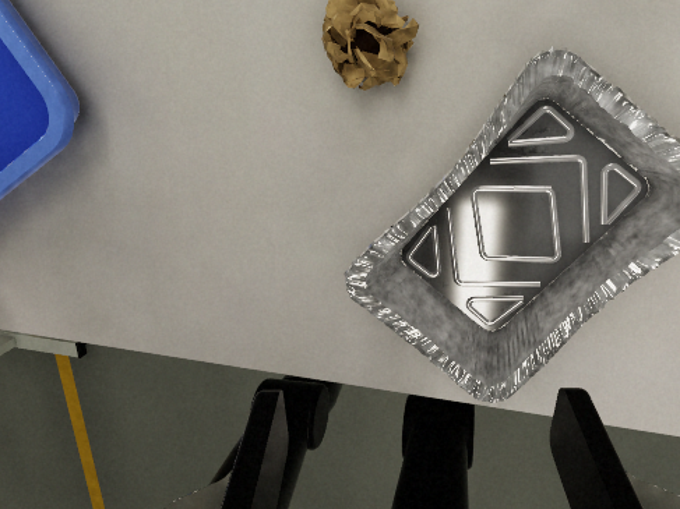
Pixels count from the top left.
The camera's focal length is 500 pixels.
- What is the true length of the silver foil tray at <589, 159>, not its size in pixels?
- 22.4 cm
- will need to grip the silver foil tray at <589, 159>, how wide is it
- 13.9 cm
